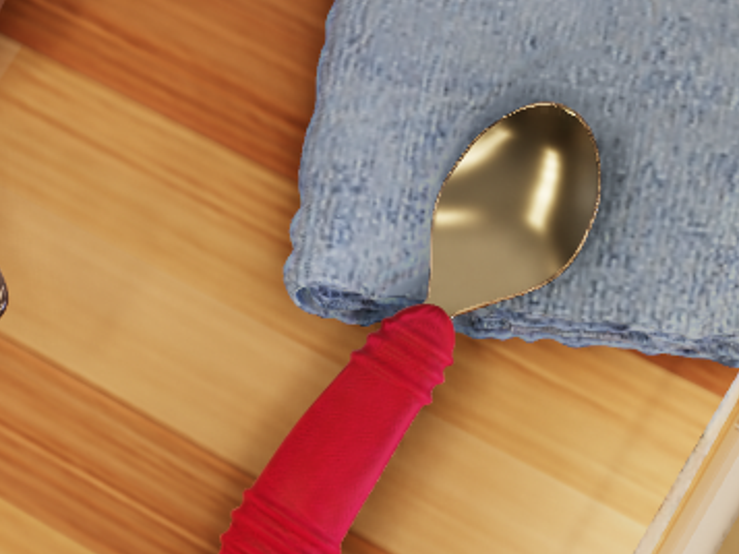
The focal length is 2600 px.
Prompt: How long would a straight line from the spoon near [481, 224] to the point at [205, 176] be? [centimeters] Round it. Write numbers in words.
Response: Six centimetres.

Prompt: At what distance from the camera does the spoon near [481, 224] appear? [centimeters] Round it. Write numbers in words.
Response: Fifty-four centimetres.

Prompt: Looking at this photo, what's the depth of the point at [408, 21]? [centimeters] Round it. Write numbers in words.
Response: Fifty-six centimetres.

Prompt: Find the distance between the point at [205, 176] and the camera. [centimeters] Round it. Write numbers in words.
Response: Fifty-six centimetres.

